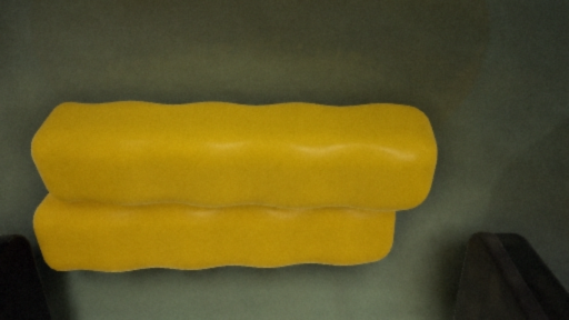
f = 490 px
[request] tcp to pixel <227, 75> along the approach axis, how far
(in millimetres)
[reply] 5 millimetres ahead.
[request] Give me the depth of pixel <365, 296>. (in millimetres)
[reply] It's 85 millimetres away.
[request] How far from the tips of my gripper is pixel <153, 81> in millimetres?
[reply] I'd put it at 30 millimetres.
[request] Would you need to slide right to line up with pixel <365, 296>? Reply YES or NO.
[reply] YES
